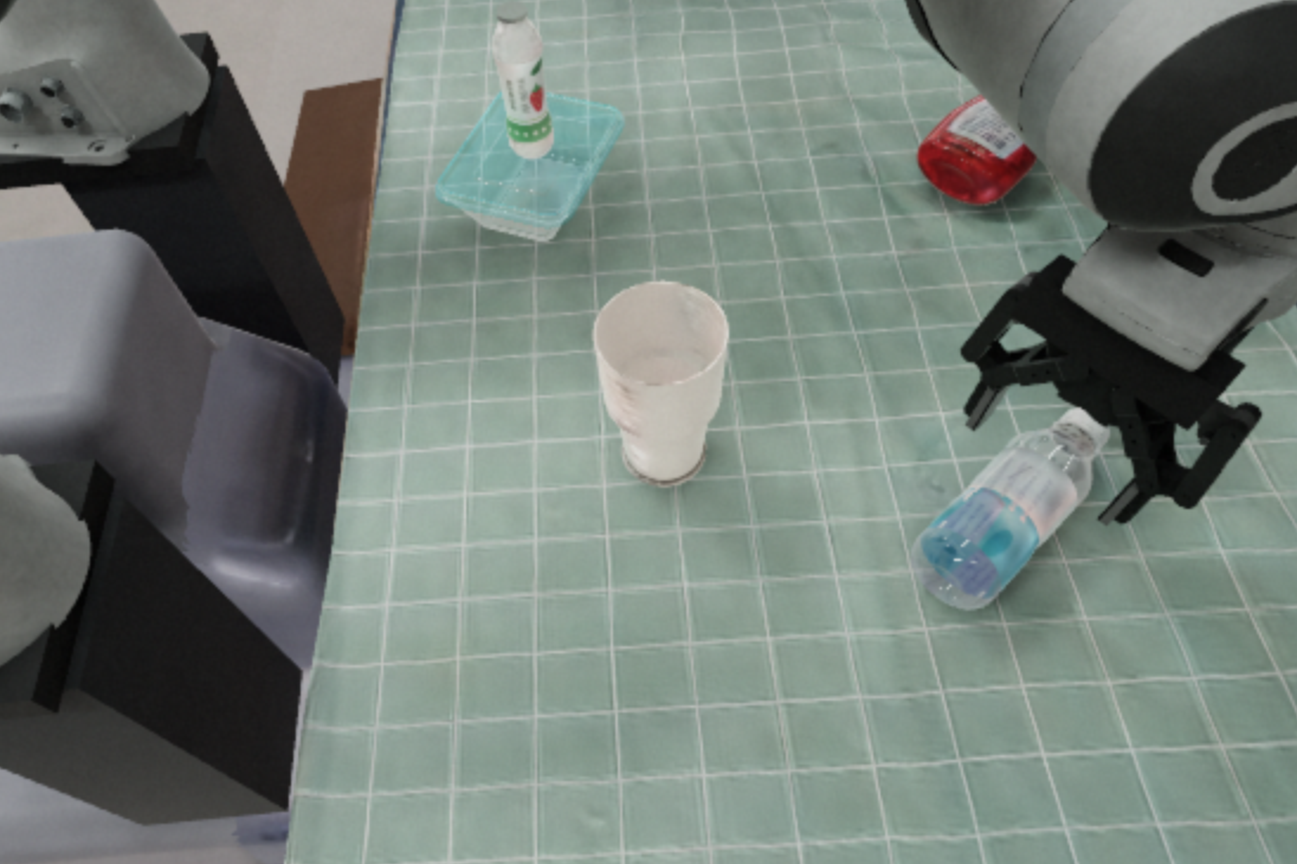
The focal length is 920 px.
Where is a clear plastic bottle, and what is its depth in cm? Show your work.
Position in the image: (1018, 495)
Endpoints: (932, 591), (1085, 433)
Size in the image = √((1085 - 932)² + (591 - 433)²) = 220 px
Physical size ≈ 14.1 cm
Depth = focal length × physical size / size in the image = 920 × 14.1 / 220 = 59.0 cm
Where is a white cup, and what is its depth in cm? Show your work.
Position in the image: (647, 396)
Endpoints: (601, 384), (721, 384)
Size in the image = 721 - 601 = 120 px
Physical size ≈ 7.1 cm
Depth = focal length × physical size / size in the image = 920 × 7.1 / 120 = 54.4 cm
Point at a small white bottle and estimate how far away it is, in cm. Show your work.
Position in the image: (517, 88)
Endpoints: (511, 2), (532, 158)
Size in the image = √((532 - 511)² + (158 - 2)²) = 157 px
Physical size ≈ 11.6 cm
Depth = focal length × physical size / size in the image = 920 × 11.6 / 157 = 68.0 cm
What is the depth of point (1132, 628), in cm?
55.9
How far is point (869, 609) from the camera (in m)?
0.575
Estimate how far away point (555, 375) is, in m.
0.688
